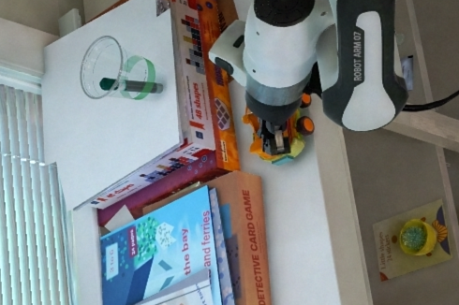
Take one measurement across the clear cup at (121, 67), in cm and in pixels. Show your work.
Real size ≈ 12.6 cm
Endpoints: (80, 66), (164, 69)
Apparent size = √((164 - 80)² + (69 - 66)²) = 84 px
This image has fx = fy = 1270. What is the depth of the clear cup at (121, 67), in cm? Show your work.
Depth = focal length · real size / apparent size = 1270 · 12.6 / 84 = 190.5 cm
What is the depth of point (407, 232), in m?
2.09
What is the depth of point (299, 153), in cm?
183.2
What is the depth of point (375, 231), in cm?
219.2
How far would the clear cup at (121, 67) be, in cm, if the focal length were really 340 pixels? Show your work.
Depth = focal length · real size / apparent size = 340 · 12.6 / 84 = 51.0 cm
